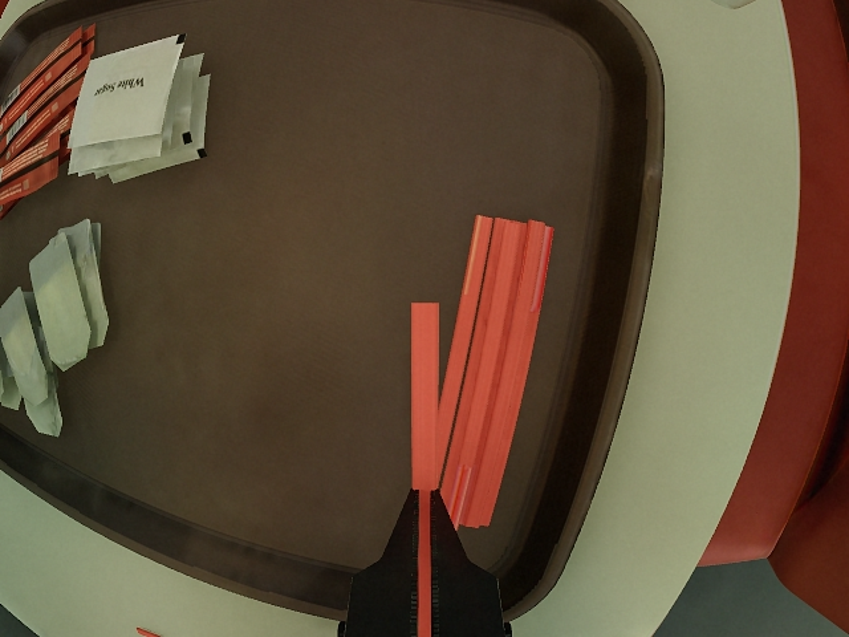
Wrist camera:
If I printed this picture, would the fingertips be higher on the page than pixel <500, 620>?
Yep

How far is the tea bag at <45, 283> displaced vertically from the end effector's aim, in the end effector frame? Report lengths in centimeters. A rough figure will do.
Up by 5 cm

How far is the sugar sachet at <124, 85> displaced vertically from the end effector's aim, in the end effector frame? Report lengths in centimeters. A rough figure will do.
Up by 13 cm

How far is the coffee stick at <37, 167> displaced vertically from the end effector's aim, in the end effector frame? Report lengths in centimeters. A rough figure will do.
Up by 10 cm

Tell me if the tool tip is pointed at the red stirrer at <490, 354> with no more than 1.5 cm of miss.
Nope

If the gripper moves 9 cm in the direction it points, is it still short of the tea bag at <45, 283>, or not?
Nope

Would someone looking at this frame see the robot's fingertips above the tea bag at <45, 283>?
Nope

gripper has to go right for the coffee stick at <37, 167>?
Nope

